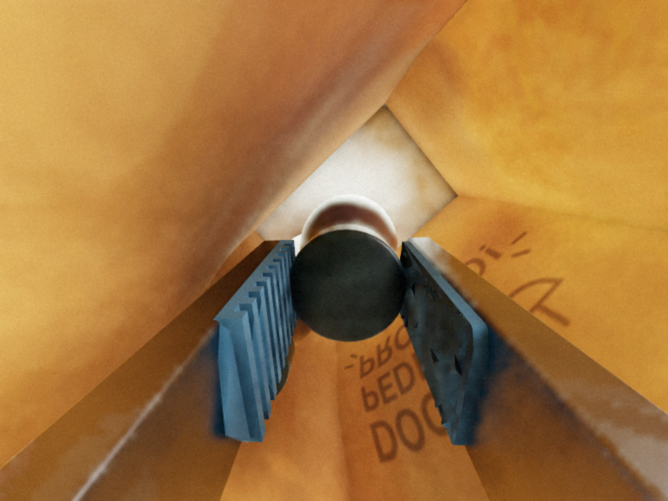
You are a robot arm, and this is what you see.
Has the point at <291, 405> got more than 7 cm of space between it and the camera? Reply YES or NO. YES
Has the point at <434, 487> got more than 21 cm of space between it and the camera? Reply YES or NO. NO
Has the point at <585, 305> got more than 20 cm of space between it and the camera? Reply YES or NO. NO
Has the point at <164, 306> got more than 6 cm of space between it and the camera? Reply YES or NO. YES
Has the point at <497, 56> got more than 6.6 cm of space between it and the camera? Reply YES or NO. YES
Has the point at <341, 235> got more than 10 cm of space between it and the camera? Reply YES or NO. NO
